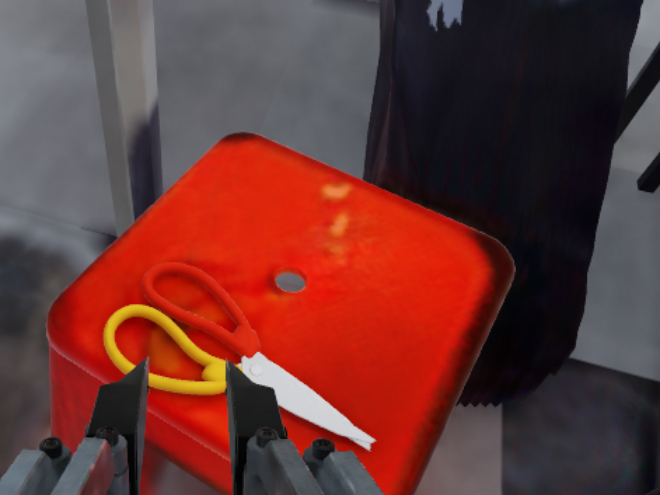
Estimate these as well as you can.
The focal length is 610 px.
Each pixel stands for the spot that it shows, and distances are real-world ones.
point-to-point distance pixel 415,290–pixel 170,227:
0.193 m
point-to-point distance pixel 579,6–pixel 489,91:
0.208 m
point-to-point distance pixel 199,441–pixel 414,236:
0.235 m
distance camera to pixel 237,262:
0.465 m
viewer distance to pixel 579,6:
0.676 m
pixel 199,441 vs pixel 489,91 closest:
Pixel 199,441
